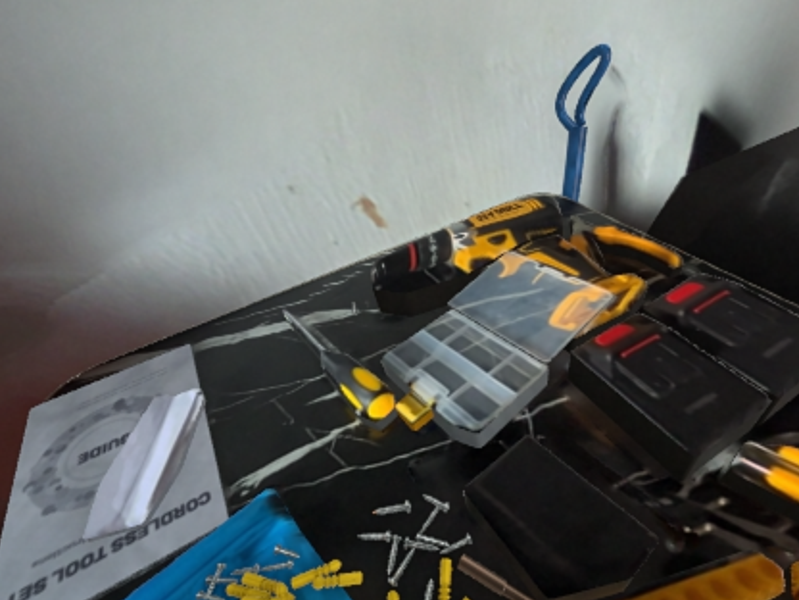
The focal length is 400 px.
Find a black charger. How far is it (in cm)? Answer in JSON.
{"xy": [561, 510], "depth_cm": 19.0}
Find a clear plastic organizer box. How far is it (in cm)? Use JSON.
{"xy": [438, 379], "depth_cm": 26.4}
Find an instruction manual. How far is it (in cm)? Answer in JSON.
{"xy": [43, 514], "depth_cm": 24.5}
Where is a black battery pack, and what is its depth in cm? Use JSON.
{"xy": [728, 320], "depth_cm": 25.3}
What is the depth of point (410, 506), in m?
0.223
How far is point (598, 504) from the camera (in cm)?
19.0
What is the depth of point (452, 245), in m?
0.325
